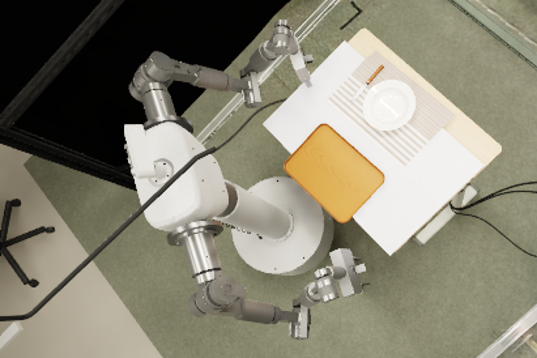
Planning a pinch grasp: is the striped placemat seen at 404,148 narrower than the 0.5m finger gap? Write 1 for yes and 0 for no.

1

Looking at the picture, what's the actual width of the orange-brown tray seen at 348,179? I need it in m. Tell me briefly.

I'd say 0.26m.

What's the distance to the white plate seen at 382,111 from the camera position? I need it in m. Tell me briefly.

Maybe 1.78m.

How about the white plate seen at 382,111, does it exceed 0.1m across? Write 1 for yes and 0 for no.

1

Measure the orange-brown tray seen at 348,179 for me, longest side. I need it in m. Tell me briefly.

I'd guess 0.38m.

